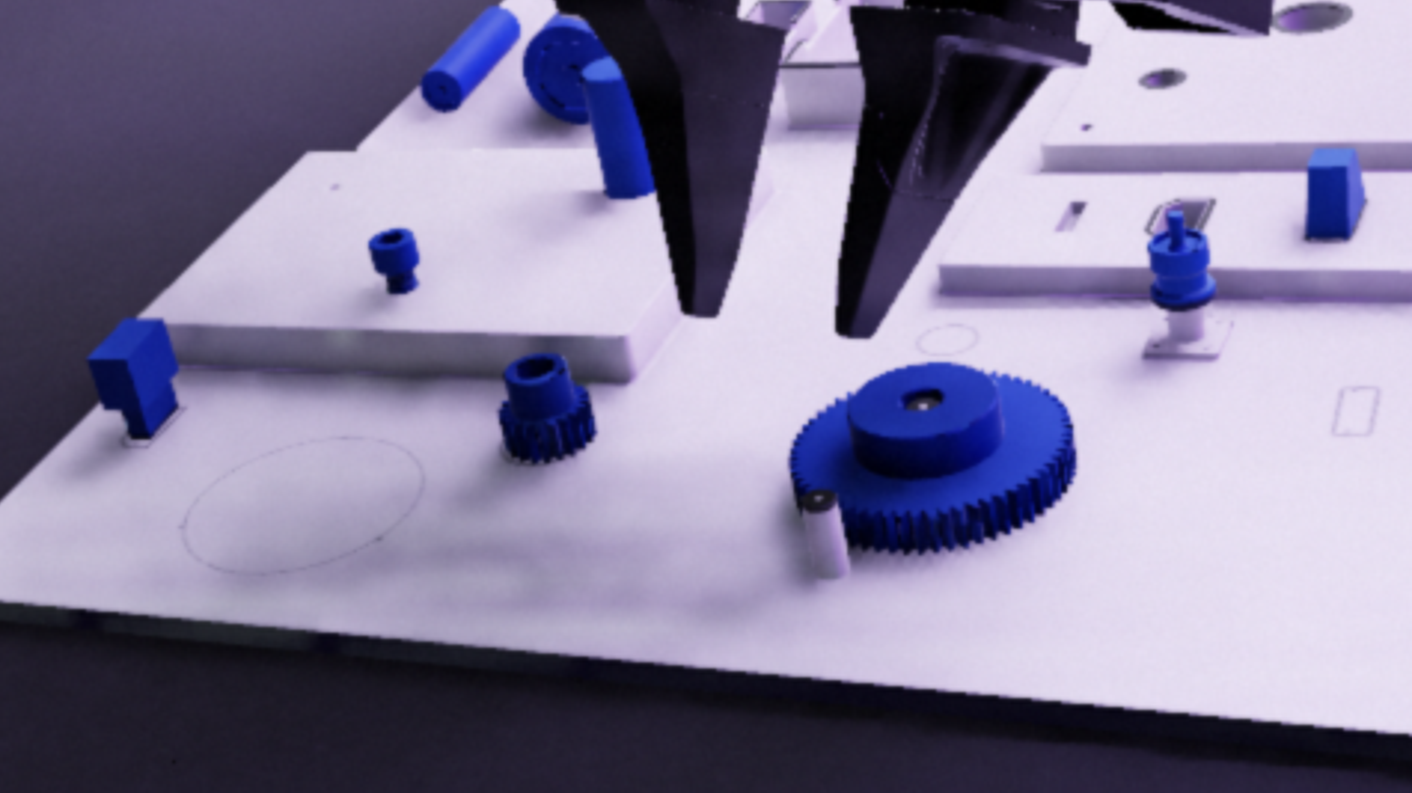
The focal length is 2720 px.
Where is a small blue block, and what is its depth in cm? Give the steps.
Location: (1333, 185)
Edge pixels: (1334, 148), (1334, 240)
Apparent span = 240 - 148 = 92 px
Physical span ~ 2.2 cm
Depth = focal length * physical span / apparent span = 2720 * 2.2 / 92 = 65.0 cm
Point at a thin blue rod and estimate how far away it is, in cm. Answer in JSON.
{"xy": [503, 28], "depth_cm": 88.4}
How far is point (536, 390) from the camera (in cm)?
65.2
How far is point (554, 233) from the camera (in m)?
0.736
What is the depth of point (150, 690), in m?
0.625
